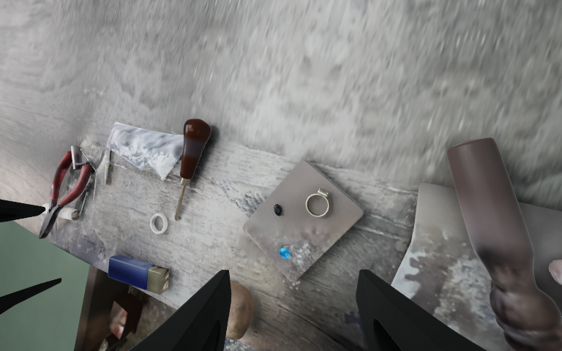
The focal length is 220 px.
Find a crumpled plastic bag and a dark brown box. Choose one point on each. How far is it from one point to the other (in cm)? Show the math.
Crumpled plastic bag: at (129, 145), depth ≈ 24.4 cm
Dark brown box: at (120, 317), depth ≈ 34.5 cm
Difference in the image plane ≈ 27.6 cm
Depth difference = 34.5 − 24.4 = 10.1 cm
Total distance = √(difference in the image plane² + depth difference²) = √(27.6² + 10.1²) = 29.4 cm
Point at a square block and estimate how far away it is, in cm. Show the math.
Position in the image: (319, 232)
Edge pixels: (265, 254), (335, 184)
Span in the image = √((335 − 265)² + (254 − 184)²) = 99 px
Real span ≈ 7.8 cm
Depth = focal length × real span ÷ span in the image = 220 × 7.8 ÷ 99 = 17.3 cm
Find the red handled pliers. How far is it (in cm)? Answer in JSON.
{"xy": [85, 169], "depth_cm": 26.2}
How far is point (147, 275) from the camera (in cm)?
22.0
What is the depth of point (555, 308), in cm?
10.5
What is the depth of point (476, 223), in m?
0.119
